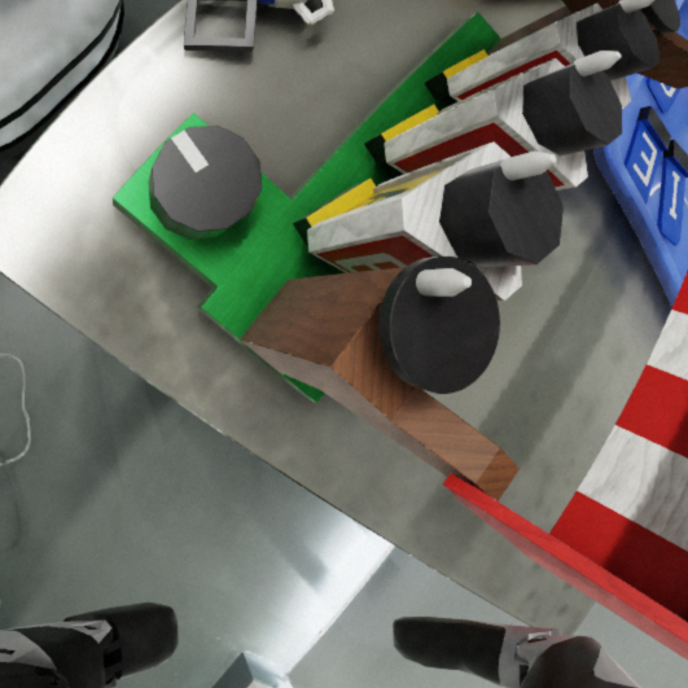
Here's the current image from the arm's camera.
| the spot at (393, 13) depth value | 25.5 cm. |
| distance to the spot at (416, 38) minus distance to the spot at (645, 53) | 10.9 cm. |
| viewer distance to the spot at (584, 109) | 13.8 cm. |
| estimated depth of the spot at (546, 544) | 11.6 cm. |
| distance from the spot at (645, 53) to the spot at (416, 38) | 14.7 cm. |
